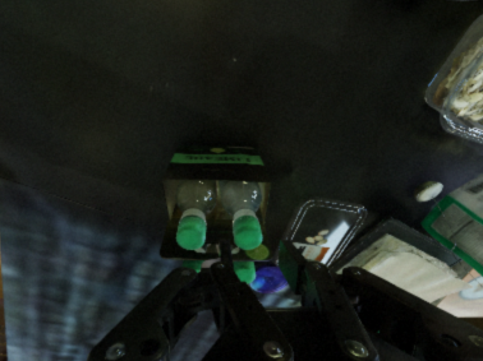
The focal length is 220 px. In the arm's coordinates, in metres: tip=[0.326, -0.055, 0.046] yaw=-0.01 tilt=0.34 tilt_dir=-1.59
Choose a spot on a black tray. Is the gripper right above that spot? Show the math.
Black tray: at (422, 241)
Spot straight below the gripper: (249, 229)
Gap right in the image: about 0.334 m
Gap up in the image: about -0.132 m
Image right, in the arm's axes = (cos(yaw), sin(yaw)) = (cos(-0.01), sin(-0.01)) = (1.000, -0.010)
Image up, in the arm's axes = (-sin(yaw), cos(yaw)) = (0.010, 1.000)
Move = gap right * image right + gap up * image up = 0.334 * (1.000, -0.010) + (-0.132) * (0.010, 1.000) = (0.333, -0.135) m
Goal = tip + move = (0.326, -0.055) + (0.333, -0.135) = (0.659, -0.190) m
Distance to move = sqrt(0.333^2 + (-0.135)^2) = 0.359 m
Lined up (within 0.02 m)? 0.359 >= 0.02, so no
